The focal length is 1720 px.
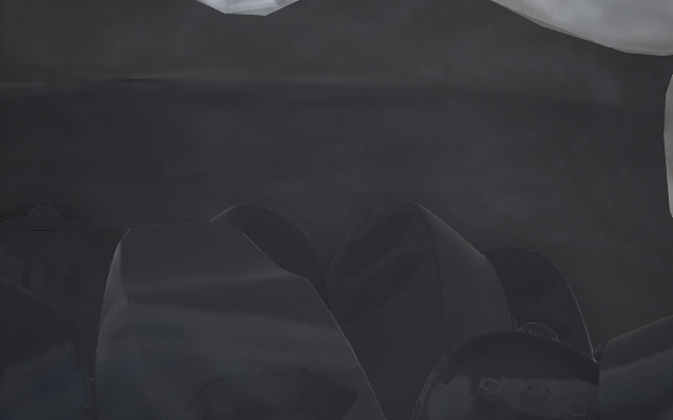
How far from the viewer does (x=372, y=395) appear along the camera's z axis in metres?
0.36

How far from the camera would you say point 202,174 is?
0.62 metres

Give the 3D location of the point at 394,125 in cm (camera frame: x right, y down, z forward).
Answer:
(2.1, -3.0, 61.8)

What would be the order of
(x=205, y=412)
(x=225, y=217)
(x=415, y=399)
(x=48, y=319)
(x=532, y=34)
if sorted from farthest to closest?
1. (x=532, y=34)
2. (x=225, y=217)
3. (x=415, y=399)
4. (x=48, y=319)
5. (x=205, y=412)

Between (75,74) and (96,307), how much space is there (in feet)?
0.29

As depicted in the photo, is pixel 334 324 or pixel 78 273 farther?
pixel 78 273

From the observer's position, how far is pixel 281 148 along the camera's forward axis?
0.62 m

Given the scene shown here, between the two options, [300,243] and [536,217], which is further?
[536,217]

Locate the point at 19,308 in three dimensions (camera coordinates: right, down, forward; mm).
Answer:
(-74, 23, 402)

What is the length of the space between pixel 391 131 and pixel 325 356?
0.854ft

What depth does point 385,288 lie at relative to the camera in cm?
55.3

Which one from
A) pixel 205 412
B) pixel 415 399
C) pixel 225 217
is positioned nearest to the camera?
pixel 205 412

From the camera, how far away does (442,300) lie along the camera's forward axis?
512 mm

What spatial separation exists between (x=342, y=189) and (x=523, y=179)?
0.07m

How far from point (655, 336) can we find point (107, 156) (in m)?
0.26

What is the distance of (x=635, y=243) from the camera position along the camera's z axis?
605mm

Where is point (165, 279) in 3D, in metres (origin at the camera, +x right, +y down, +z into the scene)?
(-0.038, 0.016, 0.385)

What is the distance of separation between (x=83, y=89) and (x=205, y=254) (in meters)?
0.21

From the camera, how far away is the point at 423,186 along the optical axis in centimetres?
62.5

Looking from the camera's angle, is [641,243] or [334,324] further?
[641,243]

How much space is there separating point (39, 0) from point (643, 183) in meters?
0.22

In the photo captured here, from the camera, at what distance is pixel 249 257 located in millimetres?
401

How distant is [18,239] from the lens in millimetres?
573
